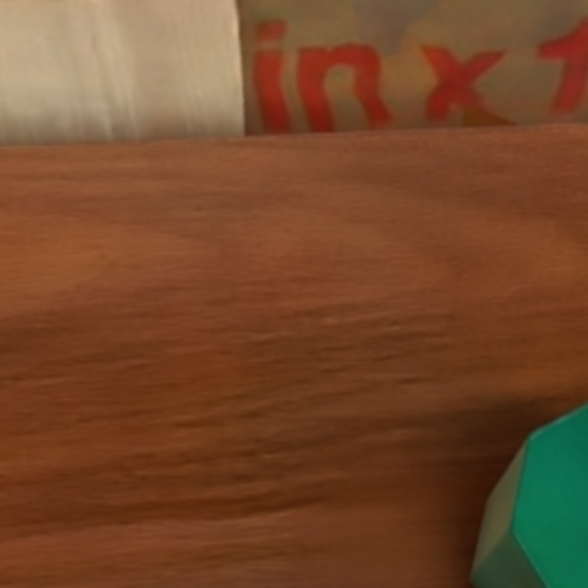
### what is distance of the spot at pixel (284, 252) to the camera
Use a full sentence.
The camera is separated from the spot at pixel (284, 252) by 21.3 cm.

### Of the spot at pixel (438, 571) and the spot at pixel (39, 158), is the latter farther from the camera? Reply YES or NO.
YES

### Measure how far the spot at pixel (284, 252) and the spot at pixel (18, 410) are from each other. Use a full sentence.
The actual distance between the spot at pixel (284, 252) and the spot at pixel (18, 410) is close to 6.6 cm.

### Between the spot at pixel (362, 140) and the spot at pixel (18, 410), which is further from where the shot was taken? Use a full sentence.
Of the spot at pixel (18, 410) and the spot at pixel (362, 140), the camera is farther from the spot at pixel (362, 140).

### Distance from the spot at pixel (39, 158) to the spot at pixel (367, 151)? Use a full sentence.
The straight-line distance between the spot at pixel (367, 151) and the spot at pixel (39, 158) is 8.0 cm.

### how far is it the spot at pixel (438, 571) to the spot at pixel (170, 270)
Use a full sentence.
As the crow flies, the spot at pixel (438, 571) to the spot at pixel (170, 270) is 8.5 cm.

